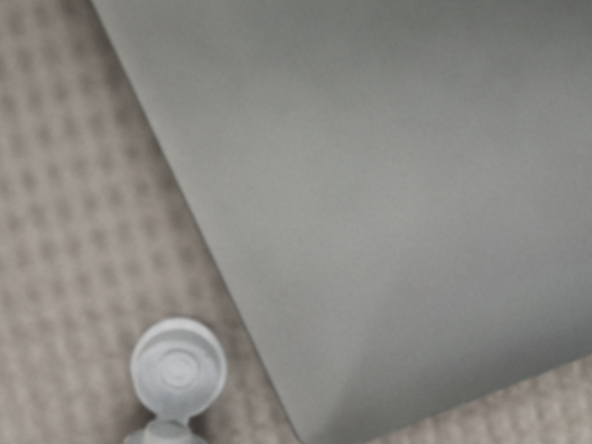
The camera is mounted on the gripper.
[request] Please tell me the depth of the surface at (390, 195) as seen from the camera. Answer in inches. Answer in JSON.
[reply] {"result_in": 13.5}
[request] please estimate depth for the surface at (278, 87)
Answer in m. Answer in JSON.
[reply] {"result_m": 0.333}
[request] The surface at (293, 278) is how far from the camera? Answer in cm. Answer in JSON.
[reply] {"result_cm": 34.9}
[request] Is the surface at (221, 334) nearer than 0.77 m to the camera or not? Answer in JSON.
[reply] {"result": true}
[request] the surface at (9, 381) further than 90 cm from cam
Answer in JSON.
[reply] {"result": false}
